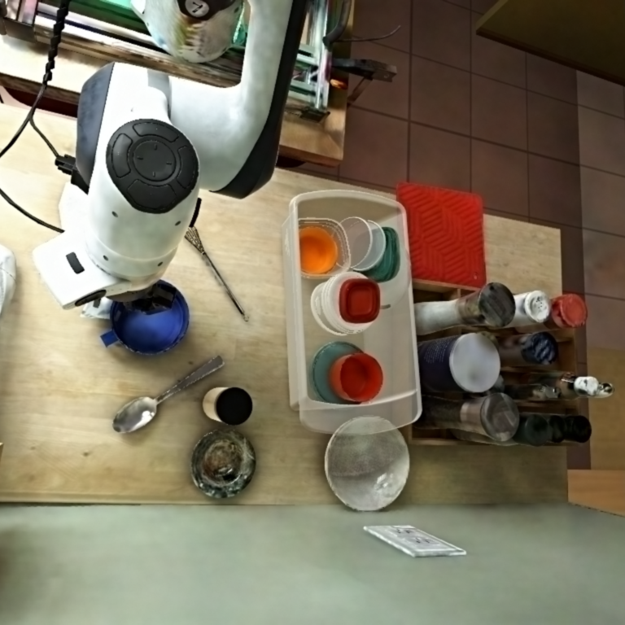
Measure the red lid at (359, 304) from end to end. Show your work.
Real size ≈ 6.8 cm
Endpoints: (359, 278), (359, 323)
Size in pixels = 323 - 278 = 45 px
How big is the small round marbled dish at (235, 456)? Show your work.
Real size ≈ 9.6 cm
Endpoints: (223, 429), (223, 497)
Size in pixels = 497 - 429 = 68 px
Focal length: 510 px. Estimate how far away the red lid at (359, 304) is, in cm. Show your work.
Distance from the camera = focal length * real size / size in pixels = 510 * 6.8 / 45 = 77.1 cm
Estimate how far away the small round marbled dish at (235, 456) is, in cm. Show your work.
Distance from the camera = focal length * real size / size in pixels = 510 * 9.6 / 68 = 72.0 cm
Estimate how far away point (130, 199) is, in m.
0.374
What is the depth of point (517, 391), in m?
0.831
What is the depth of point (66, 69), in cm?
80.6
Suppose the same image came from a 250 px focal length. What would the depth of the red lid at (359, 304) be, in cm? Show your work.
Distance from the camera = focal length * real size / size in pixels = 250 * 6.8 / 45 = 37.8 cm
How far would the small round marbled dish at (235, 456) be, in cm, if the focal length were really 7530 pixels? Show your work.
Distance from the camera = focal length * real size / size in pixels = 7530 * 9.6 / 68 = 1063.1 cm
